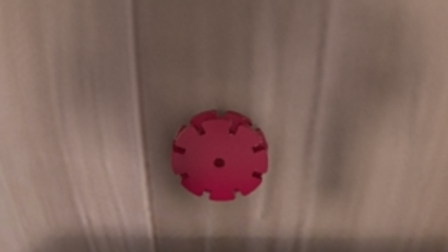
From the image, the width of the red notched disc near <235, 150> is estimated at 3.2 centimetres.
